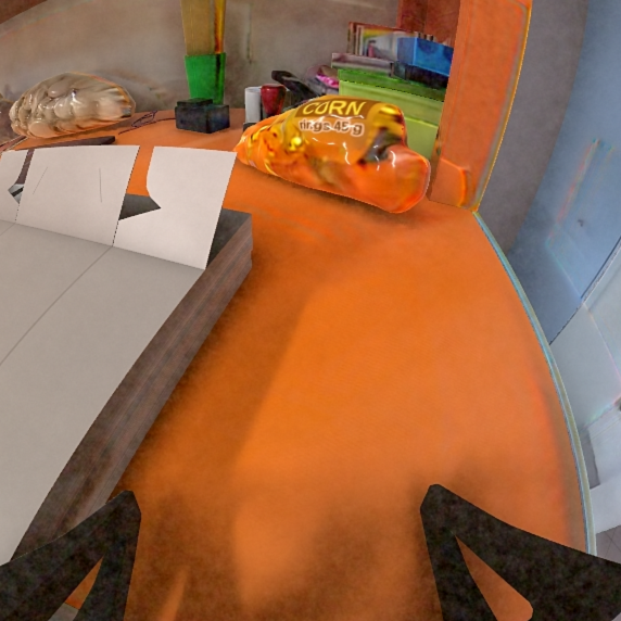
How far must I translate sideways so my jaws align with the orange snack bag located at column 379, row 154? Answer: 7.6 centimeters right
Horizontal and vertical move so the jaws point at the surface at column 224, row 213? Answer: 2.9 centimeters left / 8.7 centimeters up
image from the wrist: is it up or down to get on the orange snack bag located at column 379, row 154 Answer: up
Please tell me how far I should go up or down in the gripper's frame to center on the surface at column 271, row 106. Answer: 22.1 centimeters up
how far till the fingertips are even with the orange snack bag located at column 379, row 154 Answer: 16.3 centimeters
